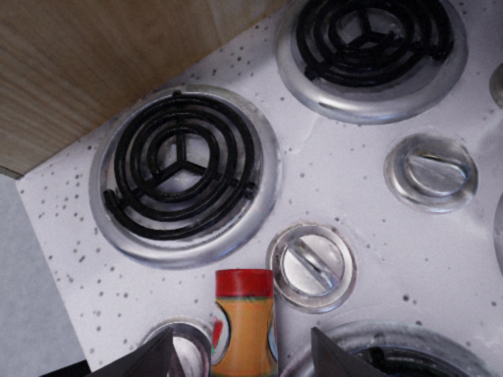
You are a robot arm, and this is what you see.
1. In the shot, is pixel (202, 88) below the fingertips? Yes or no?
No.
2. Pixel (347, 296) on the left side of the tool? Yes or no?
No.
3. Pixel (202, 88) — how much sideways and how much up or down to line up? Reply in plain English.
Move the gripper 3.1 cm to the left and 15.6 cm up.
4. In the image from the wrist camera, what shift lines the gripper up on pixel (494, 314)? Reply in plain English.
The offset is 13.4 cm to the right and 0.8 cm up.
